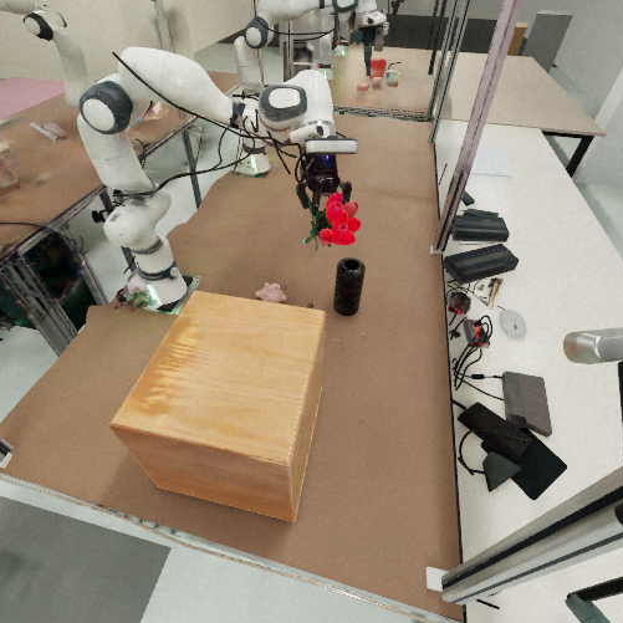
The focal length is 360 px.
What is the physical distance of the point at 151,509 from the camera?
34.90 inches

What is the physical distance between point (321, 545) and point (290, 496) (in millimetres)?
197

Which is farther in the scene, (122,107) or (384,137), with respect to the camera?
(384,137)

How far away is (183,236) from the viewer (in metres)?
1.579

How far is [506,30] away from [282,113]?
28.20 inches

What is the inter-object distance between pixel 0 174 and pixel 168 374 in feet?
6.322

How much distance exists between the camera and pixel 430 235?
1.622 m

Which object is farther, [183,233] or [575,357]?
[183,233]

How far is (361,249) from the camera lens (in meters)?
1.550

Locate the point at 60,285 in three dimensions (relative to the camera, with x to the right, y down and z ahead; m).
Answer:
(-1.350, -0.145, 1.947)

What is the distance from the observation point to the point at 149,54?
74.6 centimetres

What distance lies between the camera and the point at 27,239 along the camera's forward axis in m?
1.551

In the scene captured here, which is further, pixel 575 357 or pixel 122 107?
pixel 122 107

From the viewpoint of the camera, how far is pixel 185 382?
72.4 centimetres

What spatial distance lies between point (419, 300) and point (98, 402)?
1.088 m

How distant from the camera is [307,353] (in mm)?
776

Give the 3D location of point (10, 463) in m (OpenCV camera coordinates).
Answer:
(-0.749, 0.374, 0.943)
